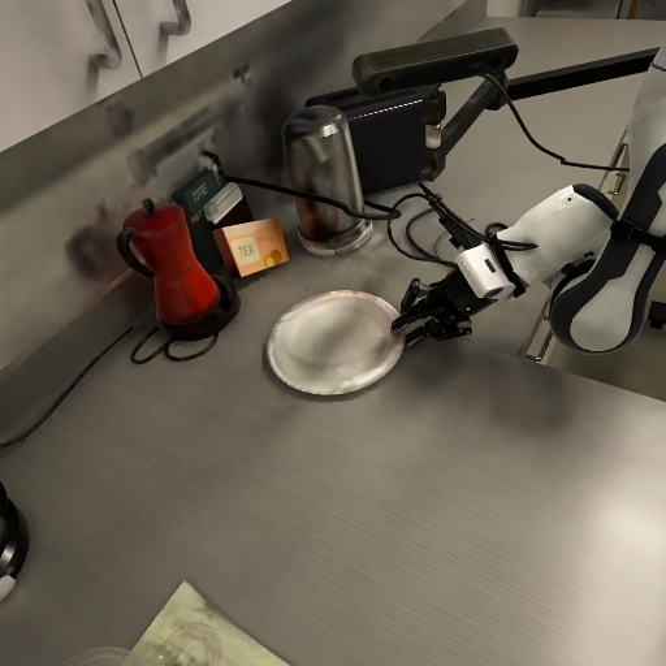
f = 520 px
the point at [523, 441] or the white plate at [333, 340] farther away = The white plate at [333, 340]
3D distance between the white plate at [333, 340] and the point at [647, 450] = 48cm
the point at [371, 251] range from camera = 105cm
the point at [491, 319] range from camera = 87cm
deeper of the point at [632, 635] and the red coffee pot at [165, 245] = The red coffee pot at [165, 245]
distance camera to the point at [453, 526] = 64cm
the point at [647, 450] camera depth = 67cm
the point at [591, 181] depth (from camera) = 113cm
